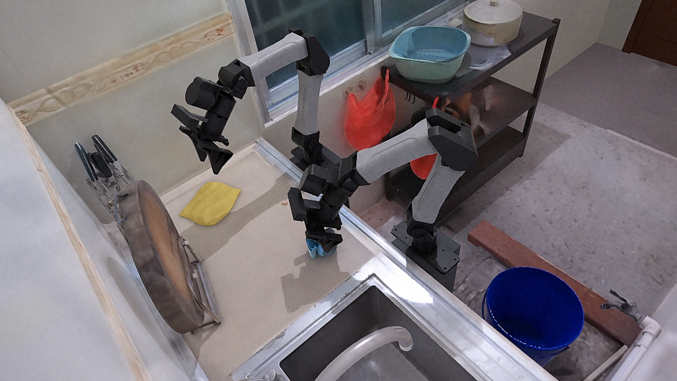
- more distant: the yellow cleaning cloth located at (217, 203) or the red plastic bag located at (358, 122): The red plastic bag
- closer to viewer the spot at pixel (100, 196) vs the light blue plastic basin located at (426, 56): The spot at pixel (100, 196)
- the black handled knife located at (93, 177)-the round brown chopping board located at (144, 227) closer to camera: The round brown chopping board
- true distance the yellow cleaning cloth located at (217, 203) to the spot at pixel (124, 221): 0.51 metres
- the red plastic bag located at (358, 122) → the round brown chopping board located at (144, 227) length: 1.11 metres
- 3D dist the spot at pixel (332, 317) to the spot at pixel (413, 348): 0.25 metres
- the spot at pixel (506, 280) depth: 1.61 metres
